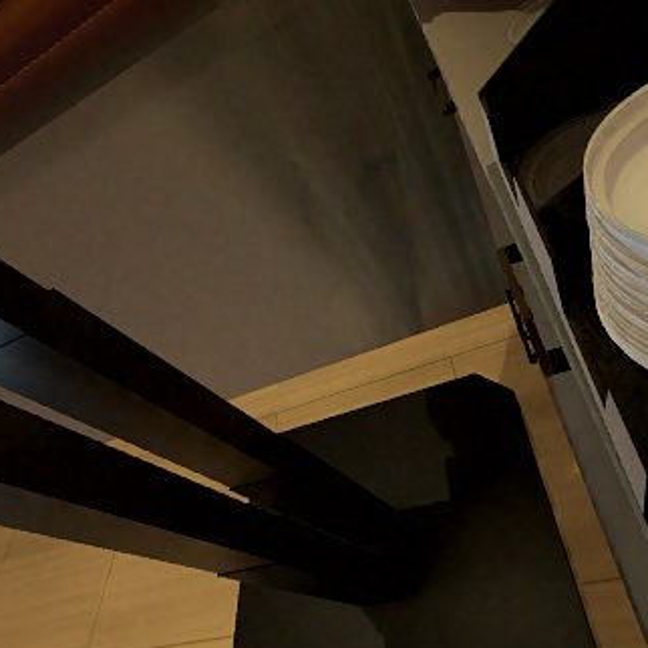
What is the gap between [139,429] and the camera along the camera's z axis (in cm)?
42.4

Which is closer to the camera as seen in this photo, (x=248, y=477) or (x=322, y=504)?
(x=248, y=477)

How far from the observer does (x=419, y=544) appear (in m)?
0.71

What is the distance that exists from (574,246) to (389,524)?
646 millimetres

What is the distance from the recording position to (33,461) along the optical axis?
0.959 ft

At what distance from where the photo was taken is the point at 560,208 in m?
0.18

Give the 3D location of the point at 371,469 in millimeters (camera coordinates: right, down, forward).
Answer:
(101, 291, 840)

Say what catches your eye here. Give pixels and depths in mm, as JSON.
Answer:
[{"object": "drawer", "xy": [548, 361], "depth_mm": 276}]

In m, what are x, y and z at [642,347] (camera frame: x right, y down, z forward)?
(0.116, 0.008, 0.142)

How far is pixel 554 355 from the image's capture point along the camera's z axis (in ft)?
0.90

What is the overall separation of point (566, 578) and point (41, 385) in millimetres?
684

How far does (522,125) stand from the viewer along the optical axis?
27.7 centimetres

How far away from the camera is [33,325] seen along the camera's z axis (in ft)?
1.07

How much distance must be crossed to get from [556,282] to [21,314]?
338 mm

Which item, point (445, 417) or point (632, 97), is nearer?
point (632, 97)

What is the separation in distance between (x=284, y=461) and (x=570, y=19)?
479mm

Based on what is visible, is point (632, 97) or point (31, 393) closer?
point (632, 97)

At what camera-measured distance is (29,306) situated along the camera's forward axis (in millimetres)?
331
